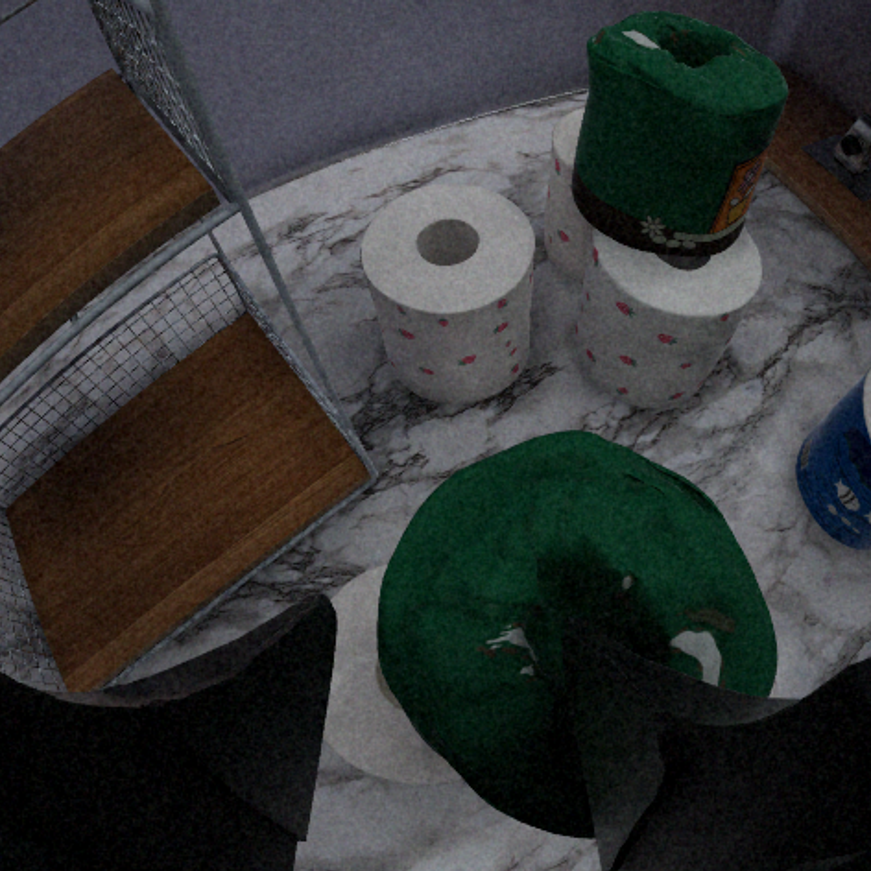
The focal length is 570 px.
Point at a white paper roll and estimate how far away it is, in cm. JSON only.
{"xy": [458, 310], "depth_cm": 30.9}
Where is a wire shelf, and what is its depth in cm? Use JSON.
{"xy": [23, 229], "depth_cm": 17.3}
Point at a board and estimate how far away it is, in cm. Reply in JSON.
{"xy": [831, 144], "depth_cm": 51.2}
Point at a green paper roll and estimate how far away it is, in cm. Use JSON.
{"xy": [646, 152], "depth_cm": 25.9}
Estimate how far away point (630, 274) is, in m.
0.313
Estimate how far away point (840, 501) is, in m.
0.322
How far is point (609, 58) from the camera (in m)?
0.234
